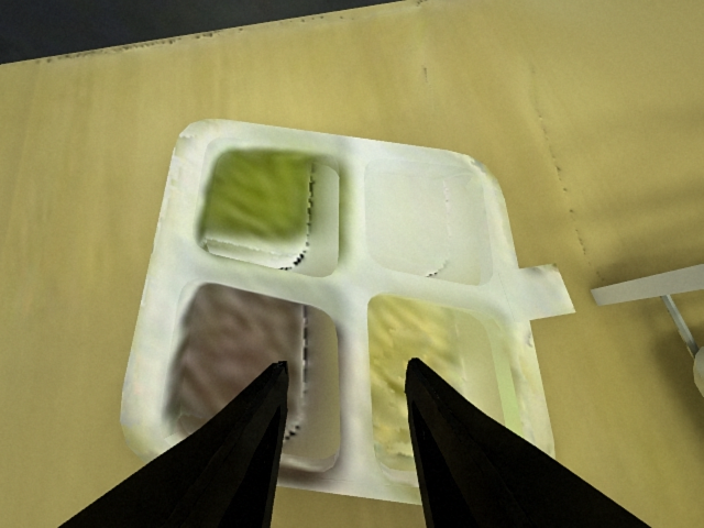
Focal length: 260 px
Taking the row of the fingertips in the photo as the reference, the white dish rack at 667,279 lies above it.
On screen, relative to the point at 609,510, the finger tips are higher.
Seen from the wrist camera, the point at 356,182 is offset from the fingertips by 0.006 metres to the right.
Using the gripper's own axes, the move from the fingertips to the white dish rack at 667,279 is 0.135 metres to the right, 0.025 metres up and 0.023 metres forward.
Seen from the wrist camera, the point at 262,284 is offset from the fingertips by 0.037 metres to the left.
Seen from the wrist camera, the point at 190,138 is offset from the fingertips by 0.082 metres to the left.
